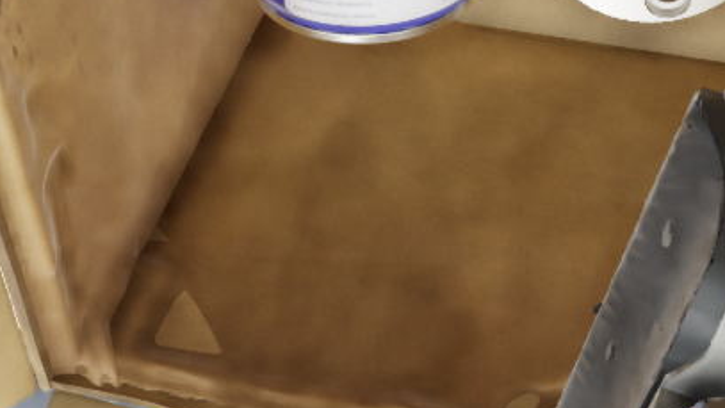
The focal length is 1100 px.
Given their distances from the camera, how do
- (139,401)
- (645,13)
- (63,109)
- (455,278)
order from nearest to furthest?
1. (63,109)
2. (139,401)
3. (455,278)
4. (645,13)

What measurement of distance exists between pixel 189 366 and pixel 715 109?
6.39 inches

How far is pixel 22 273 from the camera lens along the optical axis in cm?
21.8

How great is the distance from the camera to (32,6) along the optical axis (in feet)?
0.644

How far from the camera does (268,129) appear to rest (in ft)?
0.990

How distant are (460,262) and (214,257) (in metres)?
0.060

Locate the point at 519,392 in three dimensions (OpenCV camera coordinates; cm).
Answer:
(3.4, 4.1, 24.1)

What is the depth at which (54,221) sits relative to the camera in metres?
0.222

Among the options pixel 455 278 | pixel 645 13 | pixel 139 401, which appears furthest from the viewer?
pixel 645 13

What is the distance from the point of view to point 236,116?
305 mm

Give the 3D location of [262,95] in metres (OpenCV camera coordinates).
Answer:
(-0.029, -0.031, 0.312)

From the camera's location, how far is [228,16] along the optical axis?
30.7 centimetres

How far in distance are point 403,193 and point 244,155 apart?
45 mm

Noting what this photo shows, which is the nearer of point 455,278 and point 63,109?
point 63,109

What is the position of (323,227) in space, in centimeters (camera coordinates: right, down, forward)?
(-1.0, 0.6, 27.5)

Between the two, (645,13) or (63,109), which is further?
(645,13)

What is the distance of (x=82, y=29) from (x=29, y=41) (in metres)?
0.022

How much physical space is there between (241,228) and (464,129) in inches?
2.74

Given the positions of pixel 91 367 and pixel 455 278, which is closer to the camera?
pixel 91 367

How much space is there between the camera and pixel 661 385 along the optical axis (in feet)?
0.295

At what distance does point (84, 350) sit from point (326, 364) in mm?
54

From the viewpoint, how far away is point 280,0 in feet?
0.886

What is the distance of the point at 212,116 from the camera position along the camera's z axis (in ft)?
1.002
